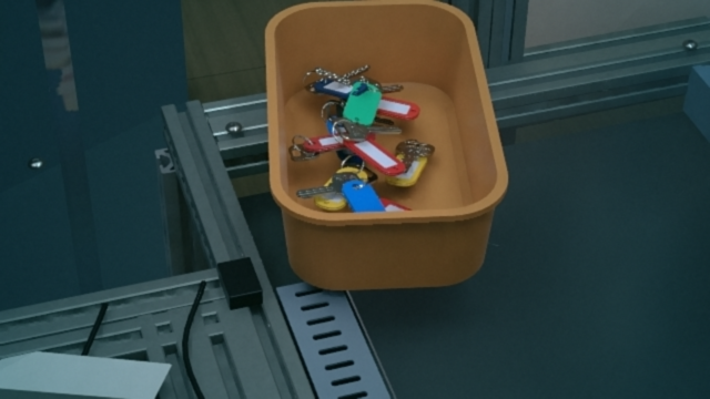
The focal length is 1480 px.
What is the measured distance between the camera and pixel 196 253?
116.4cm

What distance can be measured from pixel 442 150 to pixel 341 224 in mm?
189

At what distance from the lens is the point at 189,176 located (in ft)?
3.428

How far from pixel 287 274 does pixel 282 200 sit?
0.145 metres

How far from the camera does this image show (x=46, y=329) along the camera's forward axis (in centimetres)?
92.8

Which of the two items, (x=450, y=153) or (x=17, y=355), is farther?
(x=450, y=153)

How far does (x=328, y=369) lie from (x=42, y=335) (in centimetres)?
18.1

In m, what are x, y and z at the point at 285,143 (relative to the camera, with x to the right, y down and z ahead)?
(-0.050, -0.040, 1.056)

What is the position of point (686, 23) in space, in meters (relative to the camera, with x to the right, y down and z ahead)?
(0.270, -0.144, 1.205)

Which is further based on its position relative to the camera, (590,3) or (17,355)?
(590,3)

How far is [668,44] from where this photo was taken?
1181mm

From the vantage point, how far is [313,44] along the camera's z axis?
1096 millimetres

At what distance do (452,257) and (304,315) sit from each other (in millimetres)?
101

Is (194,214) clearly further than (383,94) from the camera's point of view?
No

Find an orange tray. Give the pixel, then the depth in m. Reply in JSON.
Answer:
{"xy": [353, 113], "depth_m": 1.032}

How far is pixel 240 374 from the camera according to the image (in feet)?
2.957

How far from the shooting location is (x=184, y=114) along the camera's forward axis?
1115 millimetres

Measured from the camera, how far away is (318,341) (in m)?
0.923
